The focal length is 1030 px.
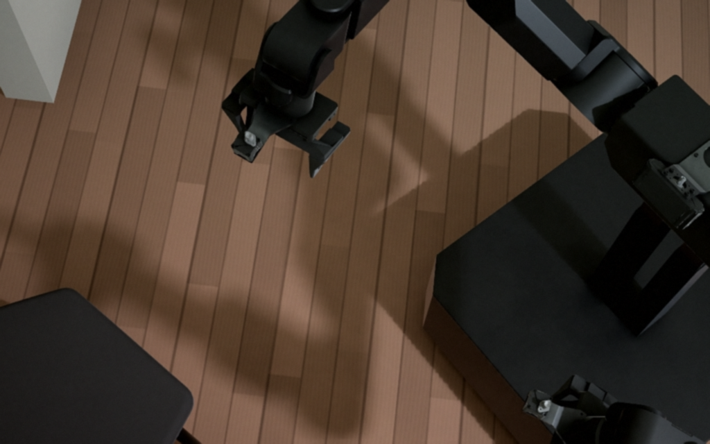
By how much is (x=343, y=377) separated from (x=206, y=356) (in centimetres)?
29.9

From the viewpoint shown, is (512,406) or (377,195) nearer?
(512,406)

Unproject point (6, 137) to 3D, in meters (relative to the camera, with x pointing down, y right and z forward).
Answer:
(-0.199, -0.822, 2.440)

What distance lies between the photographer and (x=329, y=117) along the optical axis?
1.225m

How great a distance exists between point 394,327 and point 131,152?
2.450 feet

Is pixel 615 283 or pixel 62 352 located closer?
pixel 62 352

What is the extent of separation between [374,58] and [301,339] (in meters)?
0.748

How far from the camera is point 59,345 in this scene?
5.735 ft

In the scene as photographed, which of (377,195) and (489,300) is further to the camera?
(377,195)

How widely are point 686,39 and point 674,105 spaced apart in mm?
1308

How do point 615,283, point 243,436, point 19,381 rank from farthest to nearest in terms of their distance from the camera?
1. point 243,436
2. point 615,283
3. point 19,381

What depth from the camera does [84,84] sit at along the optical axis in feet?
8.224

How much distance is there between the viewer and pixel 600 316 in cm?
205.4

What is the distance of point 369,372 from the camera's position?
7.343ft

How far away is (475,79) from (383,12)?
0.297 meters

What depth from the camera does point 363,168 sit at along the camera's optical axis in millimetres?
2441

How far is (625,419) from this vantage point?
1168 mm

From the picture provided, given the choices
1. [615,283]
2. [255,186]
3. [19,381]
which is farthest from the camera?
[255,186]

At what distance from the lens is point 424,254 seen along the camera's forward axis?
235.8 centimetres

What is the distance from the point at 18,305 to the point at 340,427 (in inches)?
29.25

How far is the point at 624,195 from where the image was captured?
7.107 ft

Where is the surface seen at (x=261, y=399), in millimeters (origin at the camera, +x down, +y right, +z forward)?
(379, -200, 2205)

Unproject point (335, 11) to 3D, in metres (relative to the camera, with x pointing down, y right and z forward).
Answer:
(-0.234, -0.022, 1.153)
